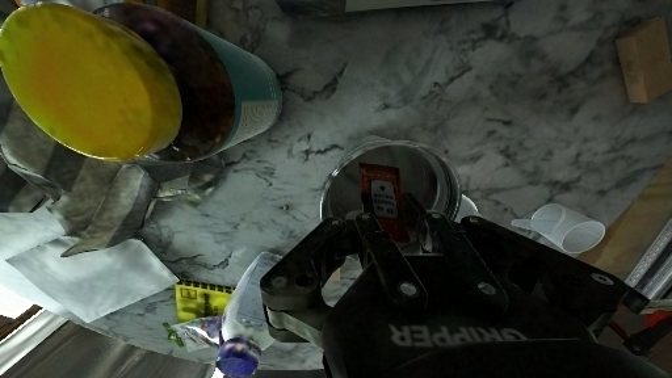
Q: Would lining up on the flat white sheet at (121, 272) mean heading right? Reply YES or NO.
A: NO
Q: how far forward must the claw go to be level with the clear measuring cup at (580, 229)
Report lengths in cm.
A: To be level with the clear measuring cup at (580, 229), the gripper must still advance 8.3 cm.
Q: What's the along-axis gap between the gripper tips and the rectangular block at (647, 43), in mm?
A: Along the gripper's pointing direction, the rectangular block at (647, 43) lies ahead of the fingertips by 85 mm.
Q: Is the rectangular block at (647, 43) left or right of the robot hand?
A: To center on the rectangular block at (647, 43), the arm must translate right.
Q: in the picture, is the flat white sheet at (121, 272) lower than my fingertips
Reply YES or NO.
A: YES.
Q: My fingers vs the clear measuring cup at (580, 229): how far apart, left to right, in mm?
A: The sideways correction needed to align the end effector with the clear measuring cup at (580, 229) is 276 mm right.
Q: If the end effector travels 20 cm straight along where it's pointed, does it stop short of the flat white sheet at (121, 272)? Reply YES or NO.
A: NO
